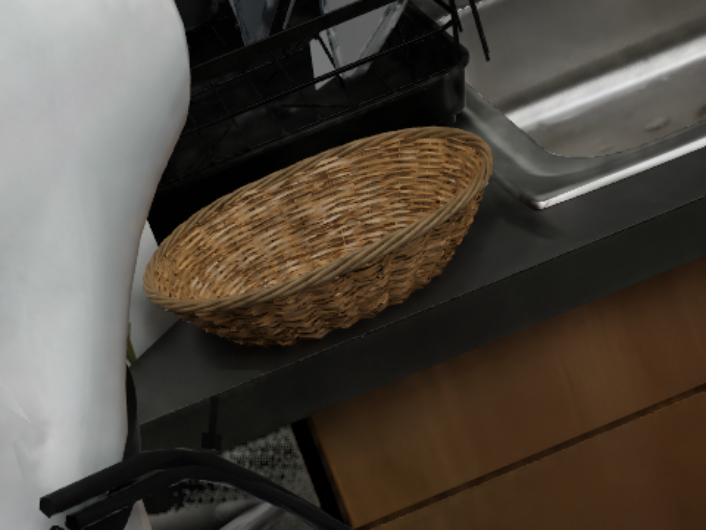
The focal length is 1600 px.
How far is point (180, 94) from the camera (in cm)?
43.0
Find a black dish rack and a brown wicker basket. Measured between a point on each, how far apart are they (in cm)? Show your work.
Black dish rack: pixel (218, 64), depth ≈ 107.4 cm
Brown wicker basket: pixel (344, 217), depth ≈ 104.2 cm
Difference in the image plane ≈ 13.3 cm
Depth difference = 107.4 - 104.2 = 3.2 cm
Total distance = √(difference in the image plane² + depth difference²) = √(13.3² + 3.2²) = 13.7 cm
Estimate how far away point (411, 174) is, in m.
1.031
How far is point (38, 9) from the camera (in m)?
0.388
